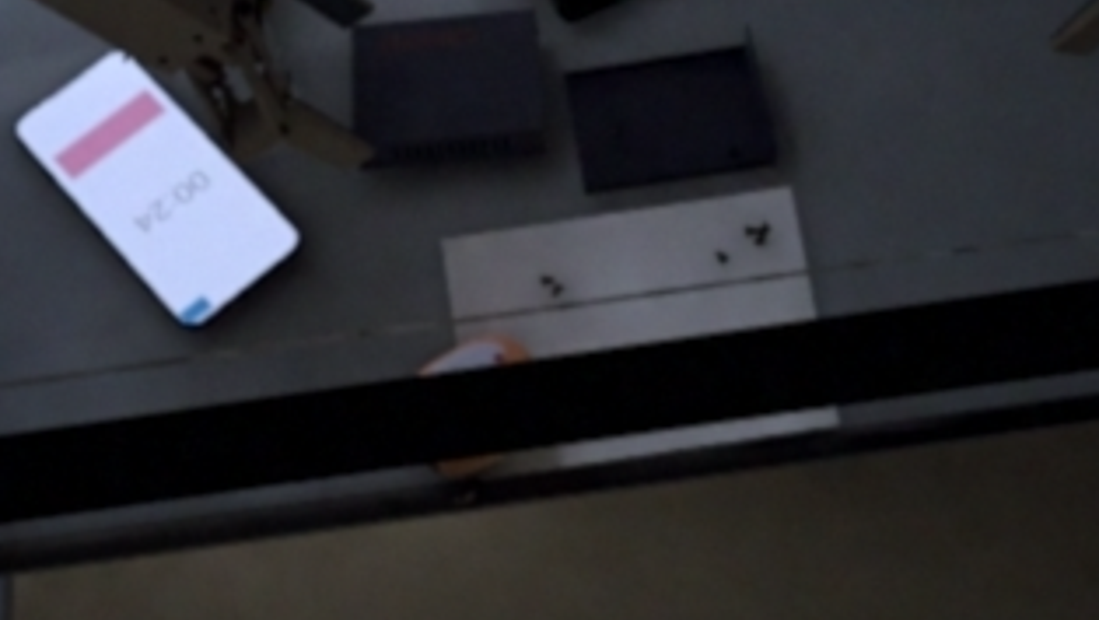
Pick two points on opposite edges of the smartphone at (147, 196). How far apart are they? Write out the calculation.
True size ≈ 7.4 cm
Edge pixels: (102, 237), (212, 140)
Apparent size = √((212 - 102)² + (237 - 140)²) = 147 px
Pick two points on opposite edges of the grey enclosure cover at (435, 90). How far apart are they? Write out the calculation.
True size ≈ 9.5 cm
Edge pixels: (353, 98), (541, 81)
Apparent size = √((541 - 353)² + (98 - 81)²) = 189 px
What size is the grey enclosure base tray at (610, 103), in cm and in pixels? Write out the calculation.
True size ≈ 9.8 cm
Edge pixels: (574, 129), (766, 95)
Apparent size = √((766 - 574)² + (129 - 95)²) = 195 px
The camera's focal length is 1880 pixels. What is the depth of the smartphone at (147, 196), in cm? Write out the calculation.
Depth = focal length × true size / apparent size = 1880 × 7.4 / 147 = 94.6 cm
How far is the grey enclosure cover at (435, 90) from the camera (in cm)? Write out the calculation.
Depth = focal length × true size / apparent size = 1880 × 9.5 / 189 = 94.5 cm
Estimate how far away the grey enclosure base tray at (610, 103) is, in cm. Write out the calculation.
Depth = focal length × true size / apparent size = 1880 × 9.8 / 195 = 94.5 cm
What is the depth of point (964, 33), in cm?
95.4
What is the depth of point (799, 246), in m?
0.90
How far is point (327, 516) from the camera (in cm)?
85.4
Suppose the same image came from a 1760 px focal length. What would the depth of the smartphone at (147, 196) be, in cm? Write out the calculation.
Depth = focal length × true size / apparent size = 1760 × 7.4 / 147 = 88.6 cm
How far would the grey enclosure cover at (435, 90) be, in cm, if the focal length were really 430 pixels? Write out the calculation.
Depth = focal length × true size / apparent size = 430 × 9.5 / 189 = 21.6 cm
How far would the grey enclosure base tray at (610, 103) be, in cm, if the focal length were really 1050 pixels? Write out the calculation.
Depth = focal length × true size / apparent size = 1050 × 9.8 / 195 = 52.8 cm
